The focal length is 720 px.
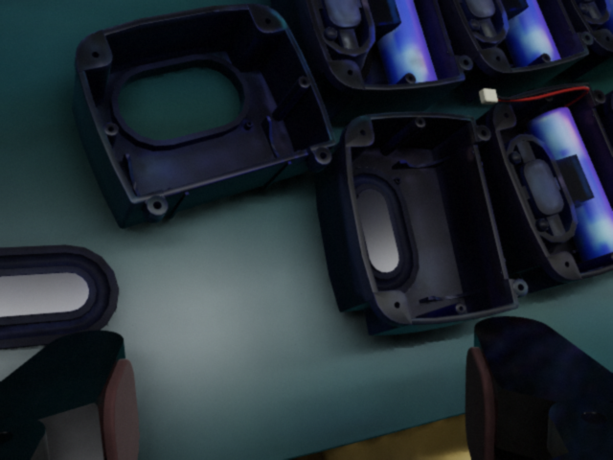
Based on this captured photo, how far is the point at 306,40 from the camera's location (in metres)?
0.26

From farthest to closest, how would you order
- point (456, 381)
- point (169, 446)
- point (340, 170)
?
point (456, 381) → point (340, 170) → point (169, 446)

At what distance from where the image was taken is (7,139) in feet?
0.78

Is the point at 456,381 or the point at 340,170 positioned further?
the point at 456,381

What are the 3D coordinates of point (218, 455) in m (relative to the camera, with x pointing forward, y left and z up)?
(0.233, 0.029, -0.073)

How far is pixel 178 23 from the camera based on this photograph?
0.789 ft

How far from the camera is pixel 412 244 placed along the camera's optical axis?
27.3 centimetres

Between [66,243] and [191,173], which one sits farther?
[191,173]

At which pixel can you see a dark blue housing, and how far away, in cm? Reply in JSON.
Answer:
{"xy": [140, 176], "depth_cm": 24.7}

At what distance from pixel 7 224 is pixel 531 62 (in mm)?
214

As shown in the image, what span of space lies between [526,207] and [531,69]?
0.199ft

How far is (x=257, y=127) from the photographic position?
0.882 feet

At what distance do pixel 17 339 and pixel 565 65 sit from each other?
0.786ft

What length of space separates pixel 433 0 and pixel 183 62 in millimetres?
102

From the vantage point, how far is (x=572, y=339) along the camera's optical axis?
0.30 meters

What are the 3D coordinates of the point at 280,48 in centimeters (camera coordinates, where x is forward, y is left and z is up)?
(25.8, 0.9, 6.5)

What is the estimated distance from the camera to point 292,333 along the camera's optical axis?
10.01 inches

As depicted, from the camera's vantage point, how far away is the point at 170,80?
264 millimetres
